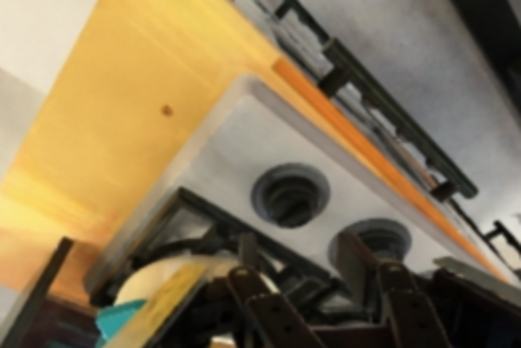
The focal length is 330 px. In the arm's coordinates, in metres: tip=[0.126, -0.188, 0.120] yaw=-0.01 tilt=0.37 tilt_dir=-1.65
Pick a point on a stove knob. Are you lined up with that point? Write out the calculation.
Stove knob: at (293, 207)
Where the gripper would land: (289, 208)
Offset right in the image ≈ 0.003 m
Offset up in the image ≈ 0.001 m
Image right, in the arm's axes = (cos(yaw), sin(yaw)) = (cos(-0.01), sin(-0.01)) = (1.000, -0.010)
Image up, in the arm's axes = (-sin(yaw), cos(yaw)) = (0.010, 1.000)
Move = offset right · image right + offset up · image up = 0.003 · (1.000, -0.010) + 0.001 · (0.010, 1.000) = (0.003, 0.001) m
Target = tip + move = (0.126, -0.188) + (0.003, 0.001) = (0.129, -0.187) m
Distance to move = √(0.003² + 0.001²) = 0.003 m
Lined up (within 0.02 m)? 0.003 < 0.02, so yes
